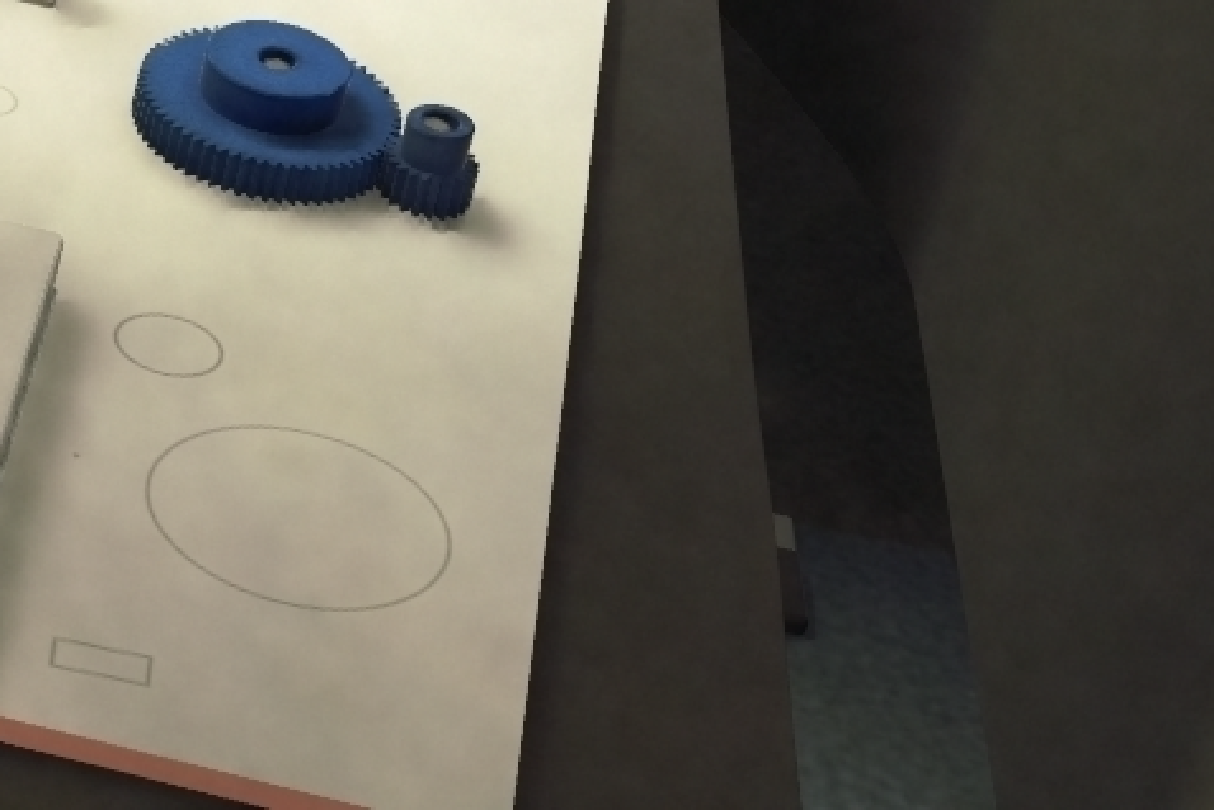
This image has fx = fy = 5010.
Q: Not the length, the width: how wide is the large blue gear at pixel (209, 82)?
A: 0.060 m
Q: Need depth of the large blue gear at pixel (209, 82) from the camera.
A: 1.138 m
